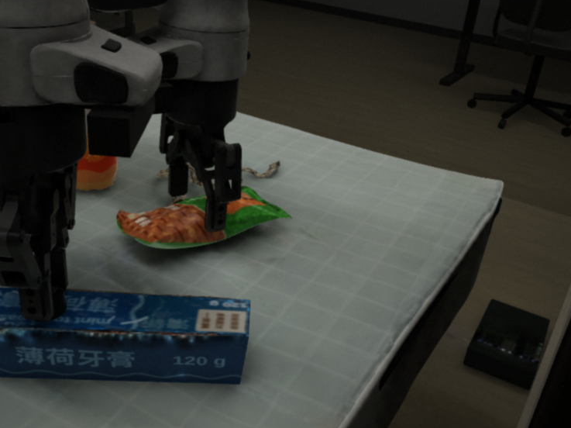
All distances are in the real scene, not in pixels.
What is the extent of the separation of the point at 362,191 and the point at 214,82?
0.326m

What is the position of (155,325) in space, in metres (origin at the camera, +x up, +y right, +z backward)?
(-0.087, -0.101, -0.481)

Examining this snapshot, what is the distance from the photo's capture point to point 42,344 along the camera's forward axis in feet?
1.537

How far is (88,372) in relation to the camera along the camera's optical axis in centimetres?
48.7

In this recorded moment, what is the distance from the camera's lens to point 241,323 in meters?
0.493

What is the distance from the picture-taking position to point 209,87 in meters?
0.596

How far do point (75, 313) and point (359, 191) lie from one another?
469mm

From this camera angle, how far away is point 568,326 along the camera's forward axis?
120.3 cm

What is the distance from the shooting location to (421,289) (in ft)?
2.145

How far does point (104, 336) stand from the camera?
1.536 ft

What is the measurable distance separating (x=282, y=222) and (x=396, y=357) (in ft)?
0.801

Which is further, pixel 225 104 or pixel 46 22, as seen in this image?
pixel 225 104

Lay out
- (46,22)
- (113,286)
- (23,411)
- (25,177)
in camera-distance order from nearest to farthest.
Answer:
(46,22) < (25,177) < (23,411) < (113,286)

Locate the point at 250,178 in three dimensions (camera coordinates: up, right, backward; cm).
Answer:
(4.9, -4.8, -85.5)

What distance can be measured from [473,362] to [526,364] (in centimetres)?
13.2

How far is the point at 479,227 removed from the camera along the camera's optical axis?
0.800m

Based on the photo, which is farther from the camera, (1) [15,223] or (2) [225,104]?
(2) [225,104]

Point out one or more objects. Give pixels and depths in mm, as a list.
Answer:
- snack bag (190, 231): 649 mm
- blue long box (166, 321): 486 mm
- black case (513, 355): 1644 mm
